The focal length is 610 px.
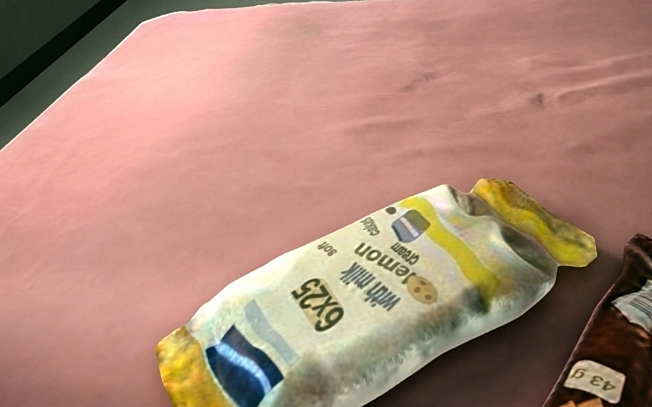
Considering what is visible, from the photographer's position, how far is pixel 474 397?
11.84 inches

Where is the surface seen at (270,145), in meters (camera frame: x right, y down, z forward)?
(-0.046, -0.048, 0.509)

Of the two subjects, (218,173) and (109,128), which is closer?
(218,173)

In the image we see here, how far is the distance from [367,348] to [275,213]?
0.169 m

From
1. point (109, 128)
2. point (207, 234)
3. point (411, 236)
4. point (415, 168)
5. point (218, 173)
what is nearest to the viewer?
point (411, 236)

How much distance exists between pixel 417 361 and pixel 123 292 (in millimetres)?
201

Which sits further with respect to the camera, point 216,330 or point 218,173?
point 218,173

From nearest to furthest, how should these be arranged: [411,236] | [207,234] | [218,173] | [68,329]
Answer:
[411,236]
[68,329]
[207,234]
[218,173]

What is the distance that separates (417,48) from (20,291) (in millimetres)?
420

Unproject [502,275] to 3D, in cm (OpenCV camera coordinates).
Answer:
(9.1, 3.7, 31.6)

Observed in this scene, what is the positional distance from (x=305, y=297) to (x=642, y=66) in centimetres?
39.0

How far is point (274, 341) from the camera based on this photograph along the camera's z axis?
0.986 ft

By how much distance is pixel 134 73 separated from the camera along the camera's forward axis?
662mm

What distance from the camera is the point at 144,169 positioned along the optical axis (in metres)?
0.505

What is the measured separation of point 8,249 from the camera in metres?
0.447

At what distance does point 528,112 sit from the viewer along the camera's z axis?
1.622 ft

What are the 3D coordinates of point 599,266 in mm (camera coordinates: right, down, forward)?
(159, 37, 356)

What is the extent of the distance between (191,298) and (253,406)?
11.8 centimetres

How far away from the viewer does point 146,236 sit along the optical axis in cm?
43.5

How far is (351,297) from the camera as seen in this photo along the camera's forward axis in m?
0.315

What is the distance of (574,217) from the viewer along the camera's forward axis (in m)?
0.392

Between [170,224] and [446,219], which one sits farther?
[170,224]

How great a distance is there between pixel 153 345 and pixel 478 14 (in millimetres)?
491
